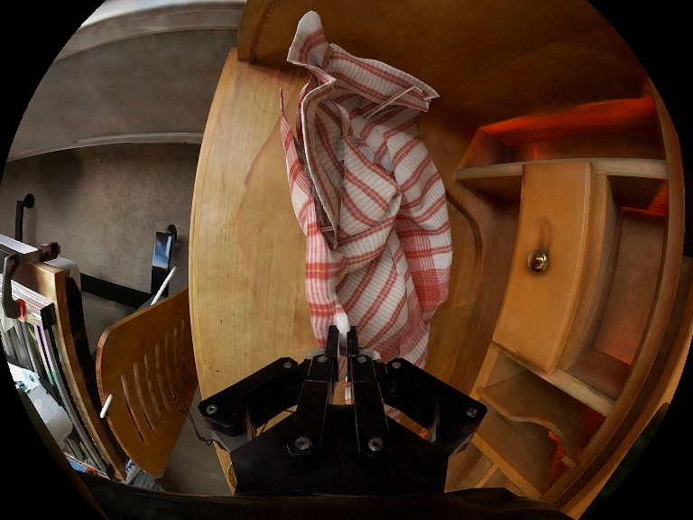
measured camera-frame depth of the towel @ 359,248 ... 9.2 in
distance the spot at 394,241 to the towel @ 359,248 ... 3.1 in
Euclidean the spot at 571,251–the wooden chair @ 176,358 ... 28.5 in
